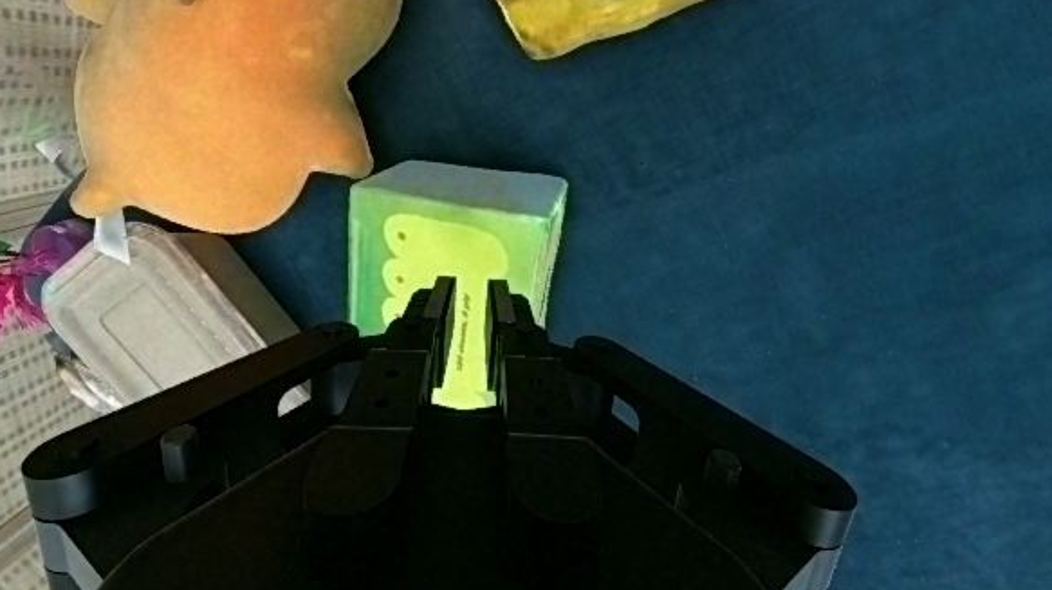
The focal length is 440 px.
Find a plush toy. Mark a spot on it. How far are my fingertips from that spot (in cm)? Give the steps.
Where the fingertips would meet: at (468, 316), depth ≈ 15.3 cm
Plush toy: at (215, 85), depth ≈ 18.6 cm
Forward = object depth - fingertip depth = 18.6 - 15.3 = 3.3 cm
Right of the fingertips ≈ -10.9 cm
Down from the fingertips ≈ -8.9 cm
Straight-line distance = √(forward² + right² + down²) = √(3.3² + (-10.9)² + (-8.9)²) = 14.5 cm
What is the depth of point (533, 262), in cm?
19.2
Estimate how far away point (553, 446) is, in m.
0.065
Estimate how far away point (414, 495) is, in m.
0.065
